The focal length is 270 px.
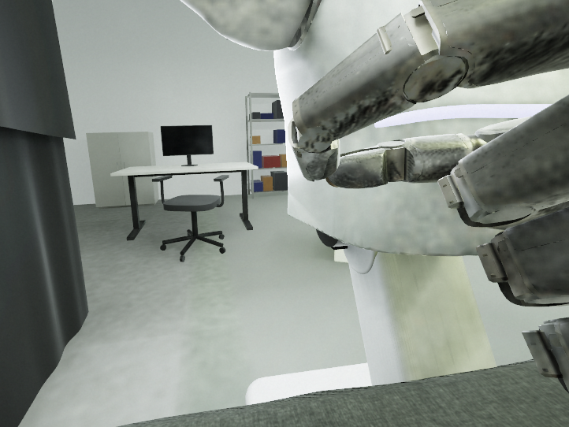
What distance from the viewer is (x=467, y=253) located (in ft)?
0.96

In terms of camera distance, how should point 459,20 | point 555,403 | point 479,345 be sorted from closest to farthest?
point 459,20, point 555,403, point 479,345

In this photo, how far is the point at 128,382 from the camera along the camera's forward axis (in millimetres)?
1140

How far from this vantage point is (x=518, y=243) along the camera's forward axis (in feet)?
0.24

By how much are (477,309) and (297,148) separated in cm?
49.9

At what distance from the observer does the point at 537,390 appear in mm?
333

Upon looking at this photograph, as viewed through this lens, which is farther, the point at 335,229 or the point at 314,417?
the point at 335,229

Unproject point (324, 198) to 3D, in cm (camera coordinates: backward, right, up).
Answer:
(-36.8, 4.7, 2.4)

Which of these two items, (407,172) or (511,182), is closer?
(511,182)

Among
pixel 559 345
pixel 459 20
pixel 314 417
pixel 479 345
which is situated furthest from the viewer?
pixel 479 345

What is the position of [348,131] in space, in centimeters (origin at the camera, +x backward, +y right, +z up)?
(-7.7, 1.7, 2.4)

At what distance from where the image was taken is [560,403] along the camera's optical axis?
1.049 ft

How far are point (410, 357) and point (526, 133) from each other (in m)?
0.43

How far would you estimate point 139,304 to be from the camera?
165.6cm

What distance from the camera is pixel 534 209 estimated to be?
0.08 meters

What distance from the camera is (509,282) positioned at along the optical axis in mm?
79

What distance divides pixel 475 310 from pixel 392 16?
43.5 cm

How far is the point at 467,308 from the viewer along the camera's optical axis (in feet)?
1.52

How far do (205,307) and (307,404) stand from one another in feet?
5.00

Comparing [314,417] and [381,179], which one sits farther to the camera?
[314,417]

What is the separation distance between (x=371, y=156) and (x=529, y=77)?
0.18m

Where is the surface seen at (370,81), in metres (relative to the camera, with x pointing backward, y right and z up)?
(-0.063, 0.019, 0.032)

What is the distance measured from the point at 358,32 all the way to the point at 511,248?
228mm
